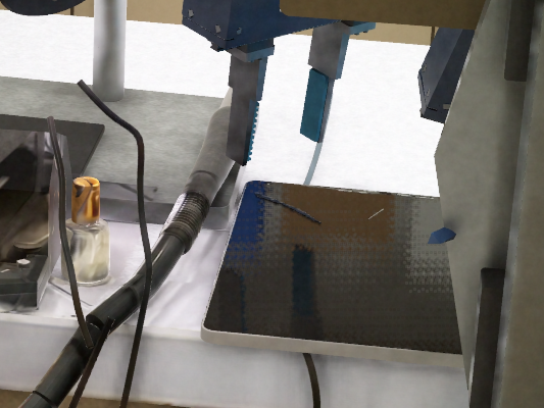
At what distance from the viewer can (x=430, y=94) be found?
106.7 cm

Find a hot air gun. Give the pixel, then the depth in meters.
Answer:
[182,221], 1.227 meters

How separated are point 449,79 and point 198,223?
24.3 cm

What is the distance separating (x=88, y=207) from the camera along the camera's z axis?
120.8 cm

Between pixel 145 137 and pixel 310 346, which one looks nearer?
pixel 310 346

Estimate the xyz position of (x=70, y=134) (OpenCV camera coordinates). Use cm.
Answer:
(-14.2, -5.0, 140.2)

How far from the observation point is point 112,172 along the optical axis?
1.352m

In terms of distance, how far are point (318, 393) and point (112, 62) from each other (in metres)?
0.413

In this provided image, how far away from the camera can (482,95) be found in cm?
57.6

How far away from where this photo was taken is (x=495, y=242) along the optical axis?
23.27 inches

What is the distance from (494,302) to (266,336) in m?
0.573

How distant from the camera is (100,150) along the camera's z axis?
1390mm

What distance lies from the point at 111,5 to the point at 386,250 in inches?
12.44

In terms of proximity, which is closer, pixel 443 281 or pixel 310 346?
pixel 310 346

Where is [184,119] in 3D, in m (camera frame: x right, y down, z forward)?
(-0.065, -0.062, 1.458)

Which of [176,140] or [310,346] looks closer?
[310,346]

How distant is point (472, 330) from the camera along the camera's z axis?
0.603 metres

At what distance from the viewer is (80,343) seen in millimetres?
1141
